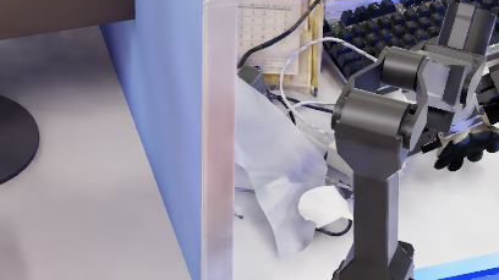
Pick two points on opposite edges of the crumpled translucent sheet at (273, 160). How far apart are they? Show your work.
Physical size: about 8.7 cm
Edges: (248, 173), (311, 143)
Size in the image = sqrt((311 - 248)^2 + (173 - 143)^2) = 70 px
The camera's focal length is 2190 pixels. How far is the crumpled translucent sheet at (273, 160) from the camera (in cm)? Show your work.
Depth = focal length * physical size / size in the image = 2190 * 8.7 / 70 = 272.2 cm
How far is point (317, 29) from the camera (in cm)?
274.2
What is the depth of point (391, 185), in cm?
222.1
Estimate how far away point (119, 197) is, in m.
2.595
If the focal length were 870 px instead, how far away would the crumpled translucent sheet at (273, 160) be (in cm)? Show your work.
Depth = focal length * physical size / size in the image = 870 * 8.7 / 70 = 108.1 cm
